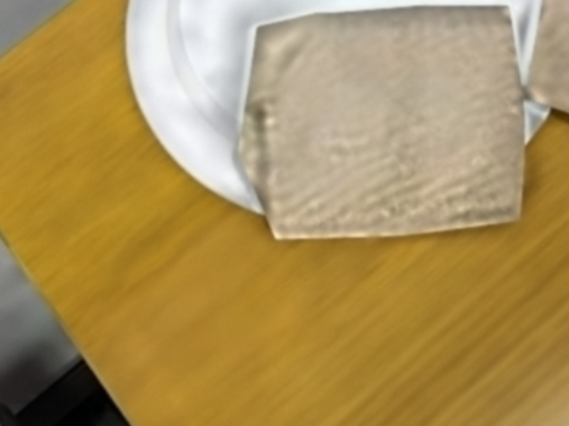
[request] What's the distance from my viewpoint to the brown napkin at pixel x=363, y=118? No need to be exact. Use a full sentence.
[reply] The range from the camera to the brown napkin at pixel x=363, y=118 is 11 in.
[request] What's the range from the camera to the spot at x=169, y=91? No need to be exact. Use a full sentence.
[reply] The picture puts the spot at x=169, y=91 at a depth of 12 in.
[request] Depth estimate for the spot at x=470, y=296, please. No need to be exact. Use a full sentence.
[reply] The camera depth at the spot at x=470, y=296 is 11 in.
